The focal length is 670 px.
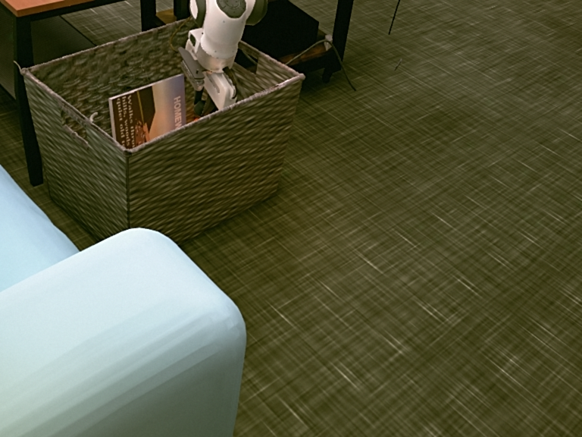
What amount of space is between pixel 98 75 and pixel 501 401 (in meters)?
1.18

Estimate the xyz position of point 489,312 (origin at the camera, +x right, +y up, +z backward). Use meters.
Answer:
(0.474, -0.224, -1.606)

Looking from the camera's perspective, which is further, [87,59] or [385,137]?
[385,137]

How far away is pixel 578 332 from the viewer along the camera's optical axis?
62.72 inches

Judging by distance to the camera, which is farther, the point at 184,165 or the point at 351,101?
the point at 351,101

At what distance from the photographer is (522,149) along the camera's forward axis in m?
2.15

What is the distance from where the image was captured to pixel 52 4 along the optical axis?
1.47m

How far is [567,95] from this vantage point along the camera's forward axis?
2456 mm

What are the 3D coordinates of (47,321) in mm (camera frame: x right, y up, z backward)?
(-223, -94, -614)

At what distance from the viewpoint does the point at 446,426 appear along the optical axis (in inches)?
53.40

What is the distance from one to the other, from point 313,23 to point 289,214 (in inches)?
26.71

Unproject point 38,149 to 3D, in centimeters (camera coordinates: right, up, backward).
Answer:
(-62.9, 17.1, -167.1)

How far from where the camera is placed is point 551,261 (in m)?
1.77

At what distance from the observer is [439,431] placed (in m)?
1.35

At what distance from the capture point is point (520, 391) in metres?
1.45

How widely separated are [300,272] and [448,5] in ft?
5.92

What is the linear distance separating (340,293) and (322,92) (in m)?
0.89

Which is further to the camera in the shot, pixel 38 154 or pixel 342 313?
pixel 38 154

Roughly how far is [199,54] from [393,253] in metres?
0.69

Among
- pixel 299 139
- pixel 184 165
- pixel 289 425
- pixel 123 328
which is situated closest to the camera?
pixel 123 328

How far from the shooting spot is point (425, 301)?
1605 millimetres

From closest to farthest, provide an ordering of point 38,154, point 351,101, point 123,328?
point 123,328, point 38,154, point 351,101

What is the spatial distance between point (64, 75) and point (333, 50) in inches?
36.89
